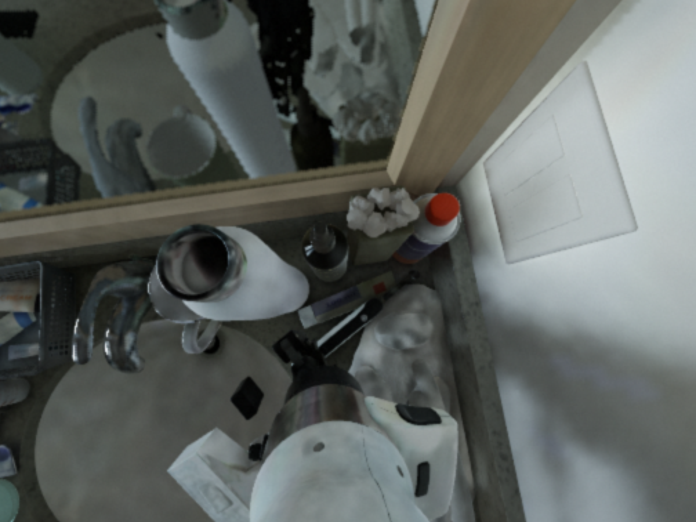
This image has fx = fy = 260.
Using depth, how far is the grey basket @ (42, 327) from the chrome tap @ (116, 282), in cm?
Approximately 14.6 cm.
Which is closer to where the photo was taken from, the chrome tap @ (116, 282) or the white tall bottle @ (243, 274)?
Pretty sure it's the white tall bottle.
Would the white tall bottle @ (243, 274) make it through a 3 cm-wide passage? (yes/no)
no
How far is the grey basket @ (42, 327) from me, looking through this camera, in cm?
The depth is 35.2 cm.
